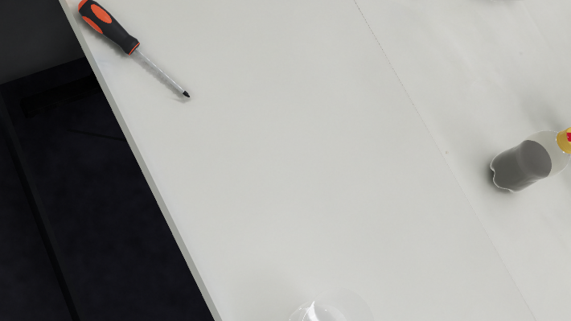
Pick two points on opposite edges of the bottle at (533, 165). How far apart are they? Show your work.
True span ≈ 5.4 cm
Edges: (520, 143), (542, 179)
Apparent span = √((542 - 520)² + (179 - 143)²) = 42 px
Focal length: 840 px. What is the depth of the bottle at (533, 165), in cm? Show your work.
Distance from the camera = focal length × true span / apparent span = 840 × 5.4 / 42 = 108.0 cm
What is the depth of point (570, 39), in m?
1.328
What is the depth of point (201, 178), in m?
1.039
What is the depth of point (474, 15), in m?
1.284
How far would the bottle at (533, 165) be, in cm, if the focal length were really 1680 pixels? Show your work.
Distance from the camera = focal length × true span / apparent span = 1680 × 5.4 / 42 = 216.0 cm
